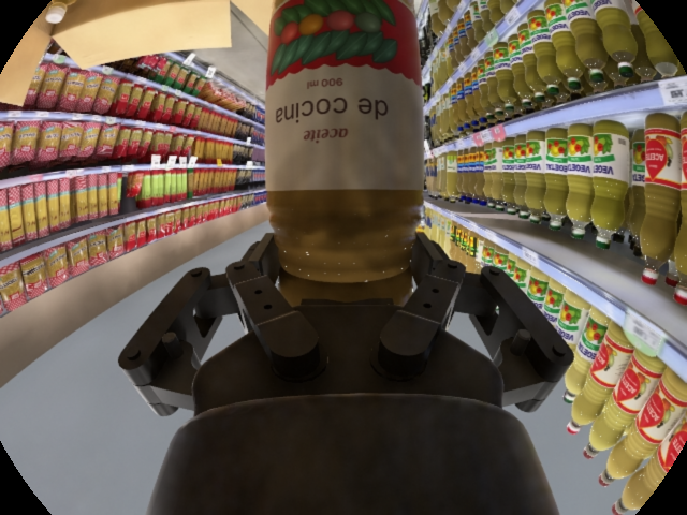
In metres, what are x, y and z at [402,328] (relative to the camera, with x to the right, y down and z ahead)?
(0.014, 0.017, 0.063)

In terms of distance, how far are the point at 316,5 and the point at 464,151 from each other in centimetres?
122.2

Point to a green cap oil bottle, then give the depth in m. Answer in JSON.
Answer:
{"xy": [608, 158], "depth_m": 0.294}

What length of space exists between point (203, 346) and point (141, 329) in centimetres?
2.9

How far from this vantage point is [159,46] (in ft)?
0.870

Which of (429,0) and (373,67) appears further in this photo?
(429,0)

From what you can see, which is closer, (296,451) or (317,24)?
(296,451)

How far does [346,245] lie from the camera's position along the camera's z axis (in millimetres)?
102

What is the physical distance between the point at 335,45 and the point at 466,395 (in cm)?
11.9

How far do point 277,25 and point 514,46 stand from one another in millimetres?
890

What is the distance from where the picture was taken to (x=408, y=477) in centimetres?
1.8

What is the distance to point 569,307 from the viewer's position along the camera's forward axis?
0.422 m

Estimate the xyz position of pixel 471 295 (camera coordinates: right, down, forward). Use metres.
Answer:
(0.054, 0.016, 0.103)

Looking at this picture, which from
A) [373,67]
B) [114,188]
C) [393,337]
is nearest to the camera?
[393,337]

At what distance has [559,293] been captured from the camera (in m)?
0.481

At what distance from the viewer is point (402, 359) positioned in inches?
2.19

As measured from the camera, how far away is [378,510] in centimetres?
1.5

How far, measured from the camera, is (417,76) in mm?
96
